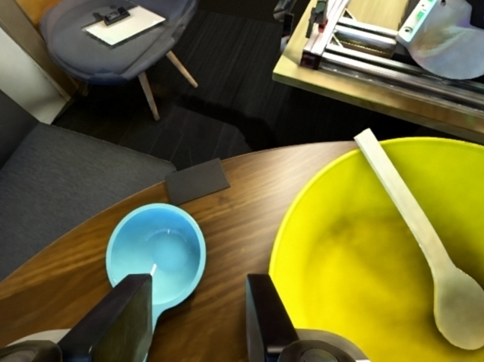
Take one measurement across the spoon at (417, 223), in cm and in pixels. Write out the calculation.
Real size ~ 14.6 cm
Edges: (372, 132), (479, 347)
Apparent size = sqrt((479 - 372)**2 + (347 - 132)**2) = 240 px
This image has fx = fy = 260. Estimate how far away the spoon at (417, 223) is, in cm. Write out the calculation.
Depth = focal length * real size / apparent size = 260 * 14.6 / 240 = 15.8 cm
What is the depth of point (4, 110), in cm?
97.0
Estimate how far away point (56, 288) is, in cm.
19.3
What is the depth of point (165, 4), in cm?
122.1
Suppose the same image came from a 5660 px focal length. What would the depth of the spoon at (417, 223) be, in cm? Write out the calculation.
Depth = focal length * real size / apparent size = 5660 * 14.6 / 240 = 344.3 cm
